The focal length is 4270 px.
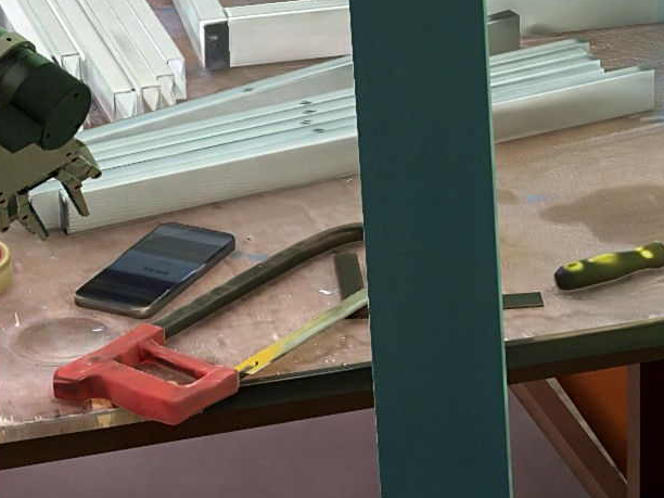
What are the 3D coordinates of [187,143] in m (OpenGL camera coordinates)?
(-0.134, 0.097, -3.942)

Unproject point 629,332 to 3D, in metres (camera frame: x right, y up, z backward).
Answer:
(0.256, -0.072, -3.664)

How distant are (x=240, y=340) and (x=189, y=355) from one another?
0.165 ft

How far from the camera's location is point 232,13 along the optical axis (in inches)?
165.10

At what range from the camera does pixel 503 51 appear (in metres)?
4.20

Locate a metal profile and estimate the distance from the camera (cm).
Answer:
(326, 127), 396.6 cm

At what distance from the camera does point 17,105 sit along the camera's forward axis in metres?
3.10

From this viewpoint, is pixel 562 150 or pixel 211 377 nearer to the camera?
pixel 211 377

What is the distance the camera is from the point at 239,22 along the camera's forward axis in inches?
164.80

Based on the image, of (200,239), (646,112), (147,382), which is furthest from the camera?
(646,112)

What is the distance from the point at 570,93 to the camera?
158.84 inches

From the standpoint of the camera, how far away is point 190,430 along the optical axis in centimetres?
361.2

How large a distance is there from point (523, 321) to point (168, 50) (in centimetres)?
61.3

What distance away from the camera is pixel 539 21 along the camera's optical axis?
4250 mm

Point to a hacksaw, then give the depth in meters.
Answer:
(165, 404), 3.508 meters

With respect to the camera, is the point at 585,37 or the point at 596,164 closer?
the point at 596,164

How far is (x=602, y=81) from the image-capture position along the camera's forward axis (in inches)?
159.26

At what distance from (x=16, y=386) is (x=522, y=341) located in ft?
1.42

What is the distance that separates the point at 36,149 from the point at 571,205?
747 millimetres

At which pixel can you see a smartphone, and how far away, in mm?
(122, 292), 3735 mm
